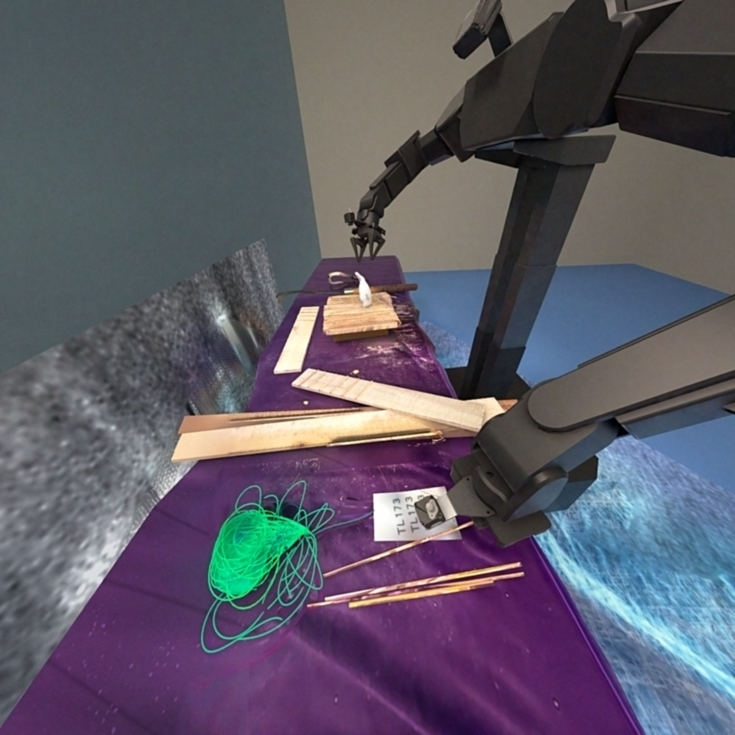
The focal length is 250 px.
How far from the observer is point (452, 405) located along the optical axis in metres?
0.499

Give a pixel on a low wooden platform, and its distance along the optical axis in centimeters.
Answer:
(347,333), 79.5 centimeters

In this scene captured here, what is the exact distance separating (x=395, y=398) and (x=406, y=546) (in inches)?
10.31

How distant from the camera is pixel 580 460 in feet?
0.750

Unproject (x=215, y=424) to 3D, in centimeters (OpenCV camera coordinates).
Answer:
(-32.7, 12.2, 53.4)

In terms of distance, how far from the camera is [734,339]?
150 mm

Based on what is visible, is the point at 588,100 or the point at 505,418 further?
the point at 588,100

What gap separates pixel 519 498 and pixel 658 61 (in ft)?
1.387

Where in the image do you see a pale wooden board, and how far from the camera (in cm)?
(445, 407), 49.5 cm

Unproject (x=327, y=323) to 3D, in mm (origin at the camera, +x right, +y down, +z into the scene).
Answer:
(-122, -135, 758)

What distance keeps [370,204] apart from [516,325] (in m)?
0.582

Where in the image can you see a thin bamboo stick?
(406, 596)

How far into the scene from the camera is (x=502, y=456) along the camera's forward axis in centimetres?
23.9

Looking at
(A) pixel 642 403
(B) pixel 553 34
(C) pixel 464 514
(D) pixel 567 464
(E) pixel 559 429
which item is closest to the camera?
(A) pixel 642 403

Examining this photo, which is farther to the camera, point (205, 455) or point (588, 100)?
point (205, 455)

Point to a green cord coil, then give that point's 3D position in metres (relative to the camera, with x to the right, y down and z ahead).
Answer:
(253,539), at (-0.155, 0.233, 0.336)

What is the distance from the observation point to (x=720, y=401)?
0.521ft

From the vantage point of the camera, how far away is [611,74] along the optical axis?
10.19 inches

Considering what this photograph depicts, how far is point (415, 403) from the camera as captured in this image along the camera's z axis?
514mm

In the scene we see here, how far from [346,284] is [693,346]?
1.155m

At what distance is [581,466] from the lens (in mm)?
785
